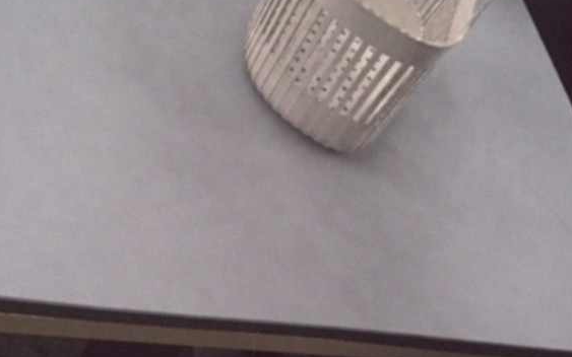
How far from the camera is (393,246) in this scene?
19.69 inches

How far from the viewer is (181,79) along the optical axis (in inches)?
19.98

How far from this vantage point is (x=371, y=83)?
1.565 feet

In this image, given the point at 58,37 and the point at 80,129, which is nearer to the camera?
the point at 80,129

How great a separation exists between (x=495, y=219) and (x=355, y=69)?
13.5cm

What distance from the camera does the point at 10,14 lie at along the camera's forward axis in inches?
18.85

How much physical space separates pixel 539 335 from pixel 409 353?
78 millimetres

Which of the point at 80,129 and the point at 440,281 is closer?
the point at 80,129

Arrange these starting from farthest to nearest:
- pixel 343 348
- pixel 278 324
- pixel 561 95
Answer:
pixel 561 95, pixel 343 348, pixel 278 324

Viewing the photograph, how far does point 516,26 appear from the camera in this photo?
0.720 meters

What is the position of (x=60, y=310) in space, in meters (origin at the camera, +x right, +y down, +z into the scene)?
(-0.105, 0.062, 0.397)

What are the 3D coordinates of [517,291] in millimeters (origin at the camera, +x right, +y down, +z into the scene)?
(138, 68, 523)

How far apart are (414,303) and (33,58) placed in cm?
24.9

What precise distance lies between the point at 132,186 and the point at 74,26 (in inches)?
4.49

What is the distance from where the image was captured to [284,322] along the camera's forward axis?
435 millimetres

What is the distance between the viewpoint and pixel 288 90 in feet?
1.658

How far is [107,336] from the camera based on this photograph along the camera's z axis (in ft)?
1.392
